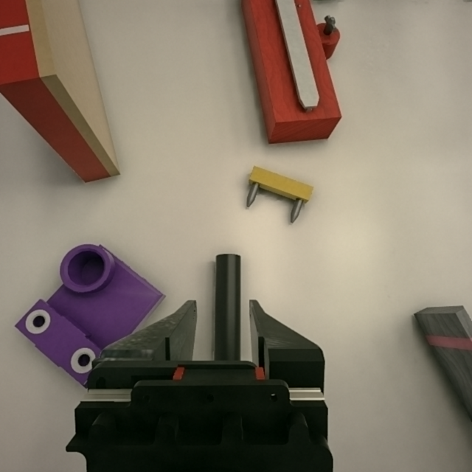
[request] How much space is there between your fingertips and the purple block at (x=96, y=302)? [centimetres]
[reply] ~9 cm
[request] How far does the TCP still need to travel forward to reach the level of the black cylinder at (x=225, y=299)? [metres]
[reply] ~0.03 m
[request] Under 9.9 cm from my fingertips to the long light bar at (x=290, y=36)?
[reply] no
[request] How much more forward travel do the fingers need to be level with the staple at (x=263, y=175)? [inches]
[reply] ~3 in
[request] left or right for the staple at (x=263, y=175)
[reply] right
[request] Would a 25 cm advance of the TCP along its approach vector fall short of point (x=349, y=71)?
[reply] no
